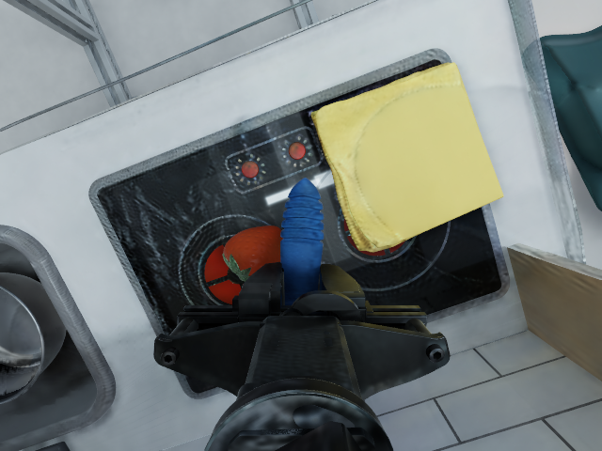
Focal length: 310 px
- Euclidean distance pixel (487,440) to the yellow folded cloth at pixel (388,152): 186mm
- pixel (267,209) distance from viewpoint: 229mm
- range to the yellow folded cloth at pixel (388,152): 216mm
- pixel (267,209) to pixel (15,319) straight line: 286mm
- pixel (15,319) minus pixel (435,248) depth: 69mm
- pixel (182,267) vs pixel (487,440) depth delta: 56mm
- pixel (504,223) depth value: 235mm
- straight-line distance pixel (504,223) to pixel (347,199): 123mm
